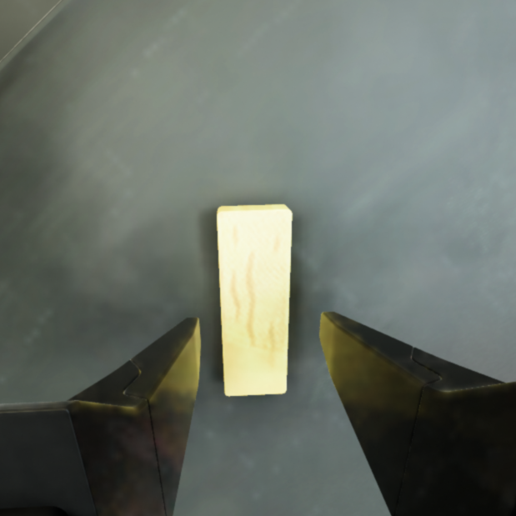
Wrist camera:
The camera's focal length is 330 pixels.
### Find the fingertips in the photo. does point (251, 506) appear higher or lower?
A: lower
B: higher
A

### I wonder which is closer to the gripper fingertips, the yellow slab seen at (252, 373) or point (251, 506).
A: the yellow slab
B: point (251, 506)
A

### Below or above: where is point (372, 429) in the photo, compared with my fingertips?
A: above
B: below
B

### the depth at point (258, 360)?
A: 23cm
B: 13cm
B

